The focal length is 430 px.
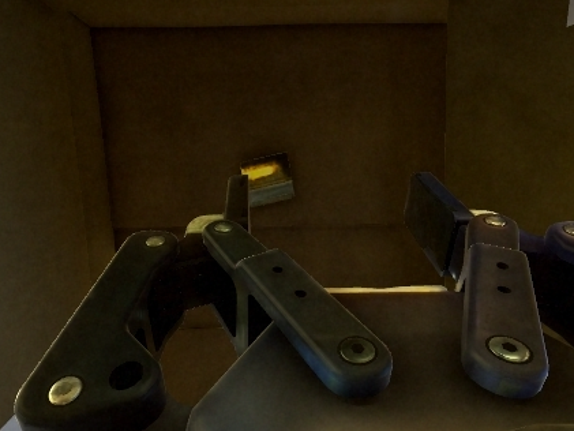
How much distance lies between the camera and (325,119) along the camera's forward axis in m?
0.393

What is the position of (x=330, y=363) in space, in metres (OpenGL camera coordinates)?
(0.007, -0.024, -0.070)

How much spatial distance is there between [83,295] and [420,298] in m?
0.281

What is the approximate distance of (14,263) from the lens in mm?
225

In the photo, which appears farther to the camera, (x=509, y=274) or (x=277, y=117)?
(x=277, y=117)

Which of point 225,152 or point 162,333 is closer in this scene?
point 162,333

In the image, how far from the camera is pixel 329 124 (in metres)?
0.394

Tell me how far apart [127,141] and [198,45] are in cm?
10.6

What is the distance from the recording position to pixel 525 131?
0.257m

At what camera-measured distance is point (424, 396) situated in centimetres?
7.3

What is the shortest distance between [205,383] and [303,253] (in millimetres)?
164

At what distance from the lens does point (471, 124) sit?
11.41 inches

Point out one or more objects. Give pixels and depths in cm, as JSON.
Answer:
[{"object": "shiny square block", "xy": [269, 184], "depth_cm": 38.4}]

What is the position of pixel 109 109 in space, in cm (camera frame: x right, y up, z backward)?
(-16.0, 9.5, -37.6)

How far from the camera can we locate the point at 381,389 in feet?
0.230

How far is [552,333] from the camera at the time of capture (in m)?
0.253

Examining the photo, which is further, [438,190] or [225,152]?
[225,152]

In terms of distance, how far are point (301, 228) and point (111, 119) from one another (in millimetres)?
202
